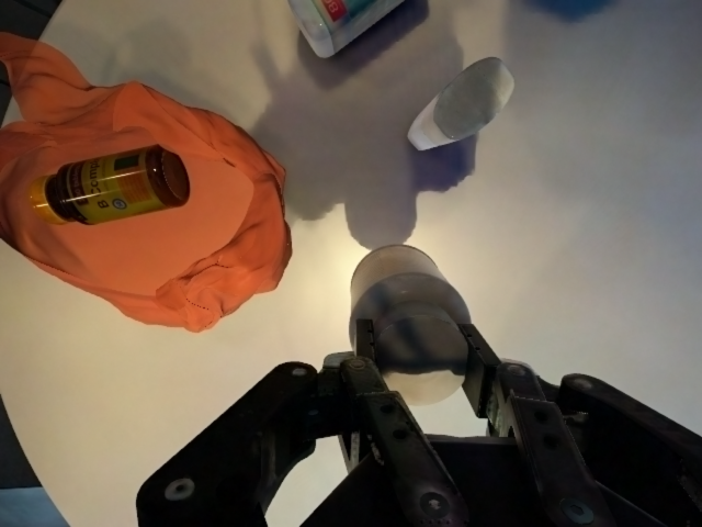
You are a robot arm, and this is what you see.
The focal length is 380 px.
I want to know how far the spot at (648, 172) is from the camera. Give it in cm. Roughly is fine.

32 centimetres.

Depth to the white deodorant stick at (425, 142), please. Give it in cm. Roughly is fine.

27 centimetres.

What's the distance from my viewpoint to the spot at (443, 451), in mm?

89 millimetres.

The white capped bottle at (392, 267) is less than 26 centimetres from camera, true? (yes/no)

Yes.

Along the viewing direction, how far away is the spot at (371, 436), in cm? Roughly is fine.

9 centimetres.

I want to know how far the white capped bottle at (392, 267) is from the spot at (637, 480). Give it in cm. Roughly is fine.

12 centimetres.

